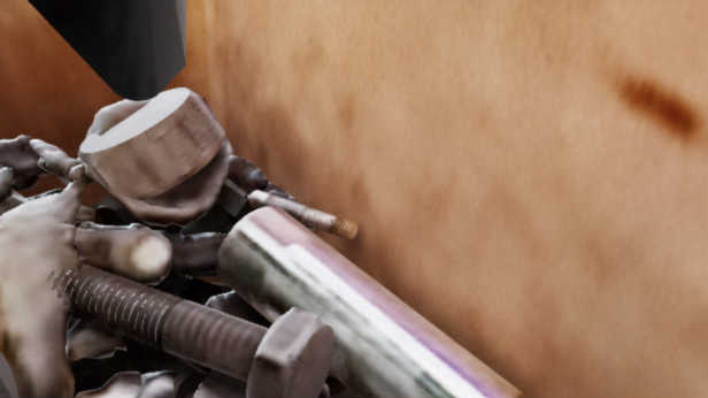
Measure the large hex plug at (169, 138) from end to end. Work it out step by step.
Physical size ≈ 2.5 cm
Opposite edges: (101, 179), (213, 112)
Apparent size = √((213 - 101)² + (179 - 112)²) = 131 px
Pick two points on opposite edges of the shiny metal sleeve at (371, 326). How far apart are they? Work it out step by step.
Physical size ≈ 1.8 cm
Opposite edges: (334, 376), (395, 295)
Apparent size = √((395 - 334)² + (376 - 295)²) = 101 px
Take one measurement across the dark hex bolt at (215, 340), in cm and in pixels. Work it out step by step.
Physical size ≈ 5.0 cm
Opposite edges: (51, 286), (326, 377)
Apparent size = √((326 - 51)² + (377 - 286)²) = 290 px
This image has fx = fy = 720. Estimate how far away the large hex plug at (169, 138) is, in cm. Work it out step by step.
Depth = focal length · physical size / apparent size = 720 · 2.5 / 131 = 13.7 cm
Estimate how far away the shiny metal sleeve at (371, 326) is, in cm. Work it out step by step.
Depth = focal length · physical size / apparent size = 720 · 1.8 / 101 = 12.8 cm
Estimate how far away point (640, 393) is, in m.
0.106
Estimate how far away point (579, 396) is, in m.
0.117
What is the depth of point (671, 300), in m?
0.095
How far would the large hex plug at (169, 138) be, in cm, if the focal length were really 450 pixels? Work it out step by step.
Depth = focal length · physical size / apparent size = 450 · 2.5 / 131 = 8.6 cm
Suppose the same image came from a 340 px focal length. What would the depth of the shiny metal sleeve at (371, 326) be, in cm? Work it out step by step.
Depth = focal length · physical size / apparent size = 340 · 1.8 / 101 = 6.1 cm
